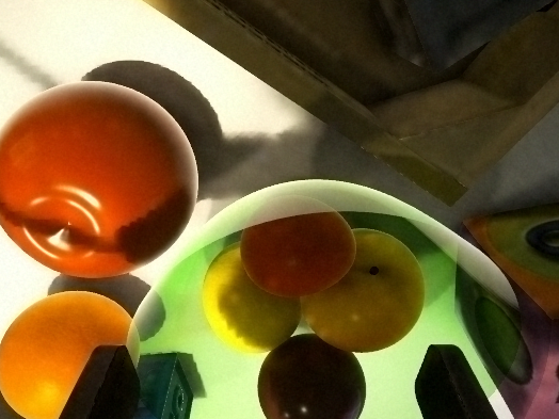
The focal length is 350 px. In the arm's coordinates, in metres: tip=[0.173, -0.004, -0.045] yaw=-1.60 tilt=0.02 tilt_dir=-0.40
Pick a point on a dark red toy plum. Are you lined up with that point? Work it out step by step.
Dark red toy plum: pixel (309, 388)
Spot straight below the gripper: (273, 272)
Offset right in the picture ≈ 0.017 m
Offset up in the picture ≈ -0.062 m
Picture right, in the arm's axes = (cos(yaw), sin(yaw)) = (cos(-1.60), sin(-1.60)) = (-0.029, -1.000)
Picture up, in the arm's axes = (-sin(yaw), cos(yaw)) = (1.000, -0.029)
Move = offset right × picture right + offset up × picture up = 0.017 × (-0.029, -1.000) + (-0.062) × (1.000, -0.029) = (-0.062, -0.015) m
Target = tip + move = (0.173, -0.004) + (-0.062, -0.015) = (0.111, -0.019) m
Length of the move = √((-0.062)² + (-0.015)²) = 0.064 m
Lined up (within 0.02 m)? 0.064 ≥ 0.02, so no
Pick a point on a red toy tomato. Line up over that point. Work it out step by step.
Red toy tomato: pixel (89, 188)
Spot straight below the gripper: (273, 272)
Offset right in the picture ≈ -0.058 m
Offset up in the picture ≈ 0.032 m
Picture right, in the arm's axes = (cos(yaw), sin(yaw)) = (cos(-1.60), sin(-1.60)) = (-0.029, -1.000)
Picture up, in the arm's axes = (-sin(yaw), cos(yaw)) = (1.000, -0.029)
Move = offset right × picture right + offset up × picture up = -0.058 × (-0.029, -1.000) + 0.032 × (1.000, -0.029) = (0.034, 0.057) m
Target = tip + move = (0.173, -0.004) + (0.034, 0.057) = (0.207, 0.053) m
Length of the move = √(0.034² + 0.057²) = 0.066 m
Lined up before the move (within 0.02 m)? 0.066 ≥ 0.02, so no
